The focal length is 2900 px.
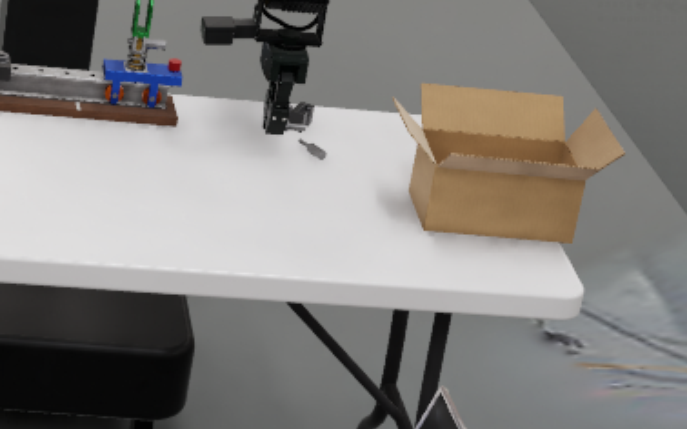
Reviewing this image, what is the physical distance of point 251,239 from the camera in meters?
3.99

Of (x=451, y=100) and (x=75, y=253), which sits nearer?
(x=75, y=253)

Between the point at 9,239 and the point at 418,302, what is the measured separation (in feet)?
1.84

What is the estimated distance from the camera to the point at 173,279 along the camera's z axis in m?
3.88

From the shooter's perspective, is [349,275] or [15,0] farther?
[15,0]

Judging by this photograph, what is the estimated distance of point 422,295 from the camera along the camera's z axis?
12.969 feet

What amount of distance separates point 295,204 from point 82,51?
87.2cm

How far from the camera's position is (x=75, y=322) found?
4863 millimetres

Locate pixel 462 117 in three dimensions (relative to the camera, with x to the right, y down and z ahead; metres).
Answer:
(0.172, -0.141, 4.207)

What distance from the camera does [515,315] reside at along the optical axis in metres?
3.99

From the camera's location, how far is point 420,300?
155.76 inches

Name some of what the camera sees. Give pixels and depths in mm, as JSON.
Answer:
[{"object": "cardboard box", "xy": [469, 139], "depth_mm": 4202}, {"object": "blue wheeled block", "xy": [155, 79], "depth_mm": 4279}]

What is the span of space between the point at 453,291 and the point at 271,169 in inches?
15.73

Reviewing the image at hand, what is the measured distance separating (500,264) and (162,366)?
0.96 m

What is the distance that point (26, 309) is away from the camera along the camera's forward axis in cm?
487.5

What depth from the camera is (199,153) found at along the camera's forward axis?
4227 millimetres

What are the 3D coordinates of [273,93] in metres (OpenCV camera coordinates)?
(-0.101, -0.175, 4.213)

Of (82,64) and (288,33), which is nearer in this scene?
(288,33)
